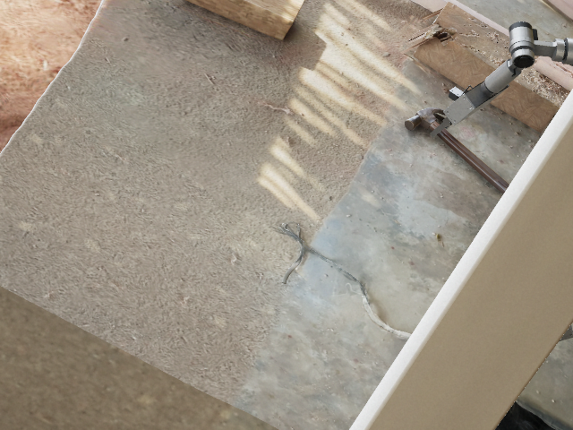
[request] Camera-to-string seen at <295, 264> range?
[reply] 442 cm
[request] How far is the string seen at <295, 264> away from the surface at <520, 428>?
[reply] 59 cm
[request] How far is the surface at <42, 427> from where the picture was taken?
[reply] 386 cm
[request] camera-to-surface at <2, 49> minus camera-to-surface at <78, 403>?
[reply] 80 cm
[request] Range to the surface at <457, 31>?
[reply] 508 cm
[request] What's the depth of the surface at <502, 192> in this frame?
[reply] 486 cm
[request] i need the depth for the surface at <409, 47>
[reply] 509 cm
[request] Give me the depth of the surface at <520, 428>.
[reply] 432 cm
